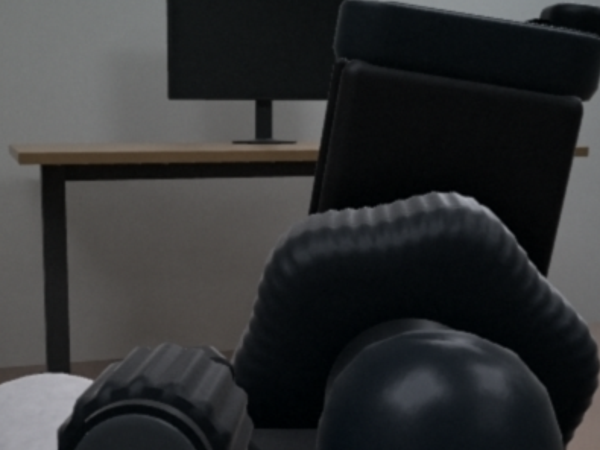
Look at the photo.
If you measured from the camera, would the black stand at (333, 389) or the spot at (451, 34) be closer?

black stand at (333, 389)

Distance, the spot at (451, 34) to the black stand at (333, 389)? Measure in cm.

6.1

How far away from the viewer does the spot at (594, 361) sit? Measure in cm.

11.1

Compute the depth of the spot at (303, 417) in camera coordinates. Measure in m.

0.112

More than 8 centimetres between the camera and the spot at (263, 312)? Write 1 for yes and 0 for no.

1

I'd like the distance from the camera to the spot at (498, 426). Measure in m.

0.079

